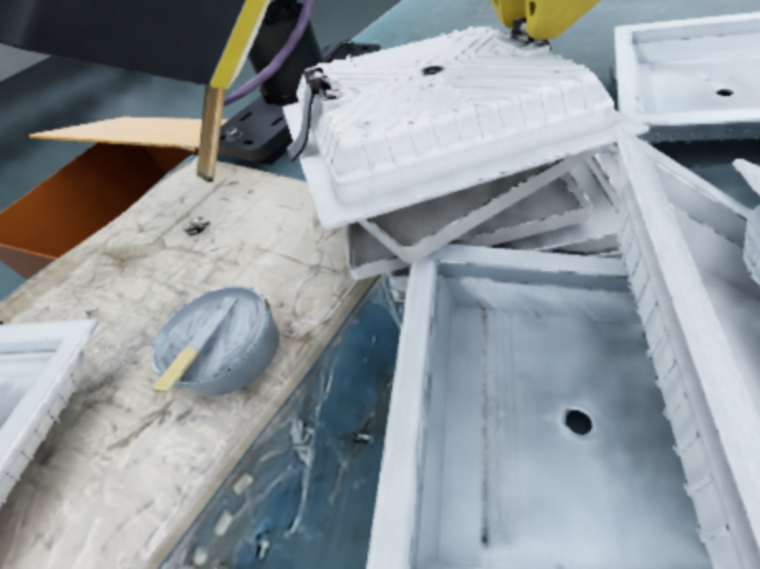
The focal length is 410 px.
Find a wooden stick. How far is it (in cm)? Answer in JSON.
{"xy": [211, 109], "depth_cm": 12.2}
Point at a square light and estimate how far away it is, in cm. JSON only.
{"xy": [462, 139], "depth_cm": 16.4}
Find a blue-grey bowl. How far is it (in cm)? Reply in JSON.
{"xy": [224, 371], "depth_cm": 18.8}
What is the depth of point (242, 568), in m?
0.17
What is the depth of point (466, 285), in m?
0.19
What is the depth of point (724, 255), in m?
0.16
